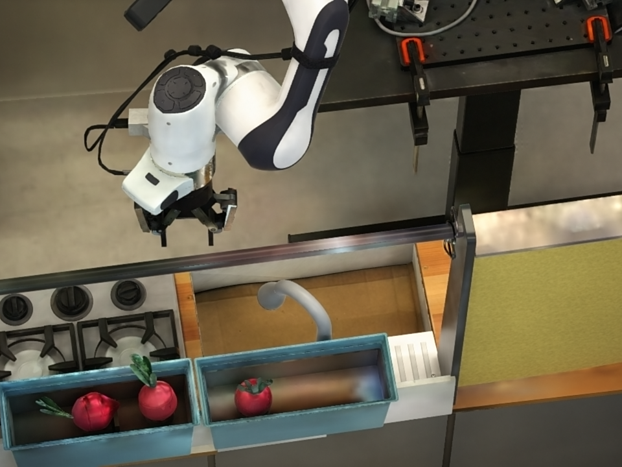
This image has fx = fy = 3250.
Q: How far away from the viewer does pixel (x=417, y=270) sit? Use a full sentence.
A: From the lens, pixel (x=417, y=270) is about 4.64 metres away.
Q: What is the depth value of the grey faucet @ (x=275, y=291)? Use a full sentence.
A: The image puts the grey faucet @ (x=275, y=291) at a depth of 4.39 metres.
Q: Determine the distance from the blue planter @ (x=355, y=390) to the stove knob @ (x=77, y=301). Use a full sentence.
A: The direct distance between the blue planter @ (x=355, y=390) and the stove knob @ (x=77, y=301) works out to 0.43 metres.
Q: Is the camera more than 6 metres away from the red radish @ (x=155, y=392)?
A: nope
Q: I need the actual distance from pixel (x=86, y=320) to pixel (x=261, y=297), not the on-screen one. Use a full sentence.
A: The straight-line distance between pixel (x=86, y=320) and pixel (x=261, y=297) is 0.27 metres.
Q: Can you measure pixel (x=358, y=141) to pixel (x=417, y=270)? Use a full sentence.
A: From pixel (x=358, y=141) to pixel (x=417, y=270) it is 0.74 metres.
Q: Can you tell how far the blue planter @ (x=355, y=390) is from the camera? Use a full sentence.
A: The z-distance from the camera to the blue planter @ (x=355, y=390) is 4.40 metres.
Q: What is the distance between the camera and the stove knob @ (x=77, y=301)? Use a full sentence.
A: The stove knob @ (x=77, y=301) lies at roughly 4.55 metres from the camera.
